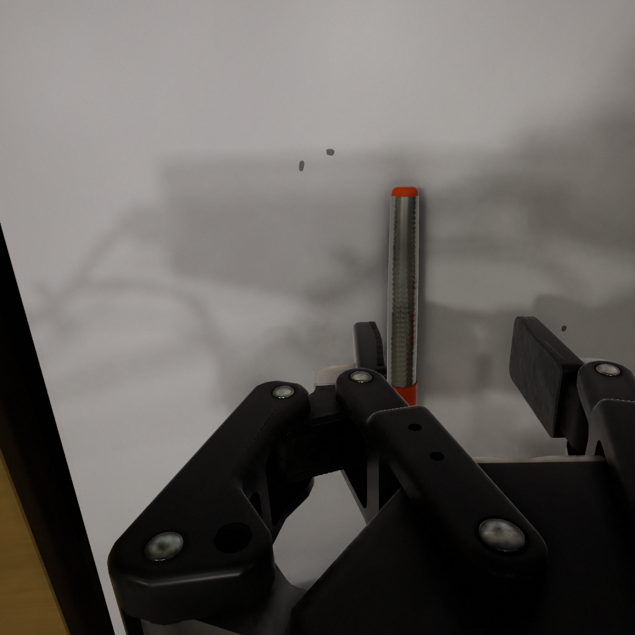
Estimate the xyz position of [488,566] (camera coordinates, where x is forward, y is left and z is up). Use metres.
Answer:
(0.067, -0.022, -0.032)

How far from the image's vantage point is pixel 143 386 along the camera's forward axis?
0.722ft

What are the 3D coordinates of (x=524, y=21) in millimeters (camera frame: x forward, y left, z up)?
(172, -69, 98)

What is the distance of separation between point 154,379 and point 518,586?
0.180 meters

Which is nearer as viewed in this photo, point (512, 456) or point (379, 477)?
point (379, 477)

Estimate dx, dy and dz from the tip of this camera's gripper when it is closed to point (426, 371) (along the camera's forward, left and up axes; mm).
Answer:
(45, -5, -14)

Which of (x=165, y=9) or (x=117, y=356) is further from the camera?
(x=117, y=356)

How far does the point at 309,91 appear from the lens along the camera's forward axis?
0.180 meters

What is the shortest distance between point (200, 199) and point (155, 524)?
0.137m

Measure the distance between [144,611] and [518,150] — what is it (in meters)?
0.179

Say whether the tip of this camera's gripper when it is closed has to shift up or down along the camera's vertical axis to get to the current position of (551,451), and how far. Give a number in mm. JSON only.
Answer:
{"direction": "down", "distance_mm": 51}

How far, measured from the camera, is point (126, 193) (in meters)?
0.193

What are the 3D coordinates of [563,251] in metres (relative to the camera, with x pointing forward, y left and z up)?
(0.198, -0.094, 0.025)

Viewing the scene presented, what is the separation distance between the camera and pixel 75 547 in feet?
0.914

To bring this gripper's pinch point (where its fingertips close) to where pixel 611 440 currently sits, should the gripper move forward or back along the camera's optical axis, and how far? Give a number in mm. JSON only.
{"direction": "back", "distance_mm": 80}

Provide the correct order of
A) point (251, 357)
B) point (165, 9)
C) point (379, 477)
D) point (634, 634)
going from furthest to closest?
point (251, 357)
point (165, 9)
point (379, 477)
point (634, 634)

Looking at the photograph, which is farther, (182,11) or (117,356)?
(117,356)

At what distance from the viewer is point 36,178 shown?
192 mm

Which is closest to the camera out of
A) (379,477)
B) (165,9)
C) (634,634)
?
(634,634)

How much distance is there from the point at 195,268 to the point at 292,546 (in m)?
0.141

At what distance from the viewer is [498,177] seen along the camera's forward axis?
0.189 m

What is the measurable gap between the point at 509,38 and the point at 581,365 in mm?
114

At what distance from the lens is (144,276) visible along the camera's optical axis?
0.668ft

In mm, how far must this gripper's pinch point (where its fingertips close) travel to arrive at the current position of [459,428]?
70

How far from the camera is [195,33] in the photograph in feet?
0.573

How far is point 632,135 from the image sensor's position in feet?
0.602
